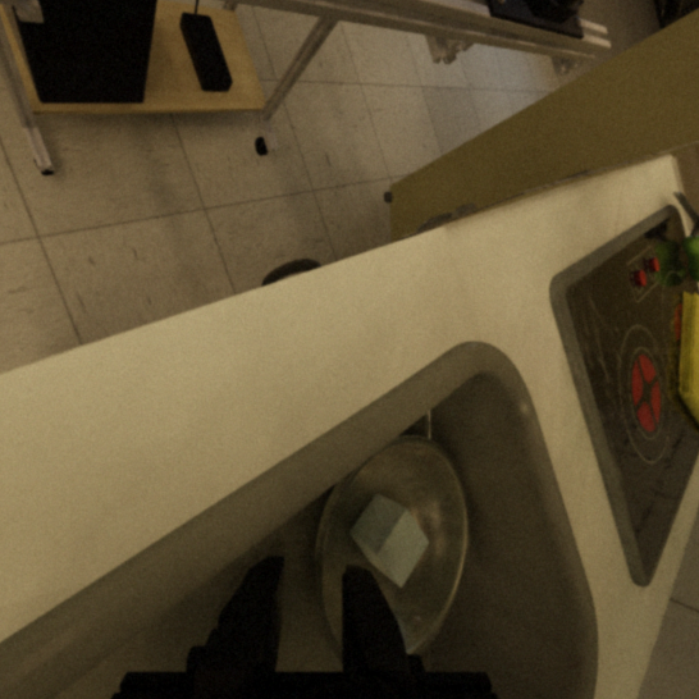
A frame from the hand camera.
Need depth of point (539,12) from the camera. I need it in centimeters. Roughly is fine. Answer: roughly 21 centimeters
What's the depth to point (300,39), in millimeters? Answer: roughly 829 millimeters
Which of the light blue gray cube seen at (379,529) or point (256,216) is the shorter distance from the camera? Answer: the light blue gray cube seen at (379,529)
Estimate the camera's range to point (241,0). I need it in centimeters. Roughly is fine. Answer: roughly 11 centimeters
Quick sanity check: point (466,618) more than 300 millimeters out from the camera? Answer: no
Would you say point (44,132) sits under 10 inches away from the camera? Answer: no
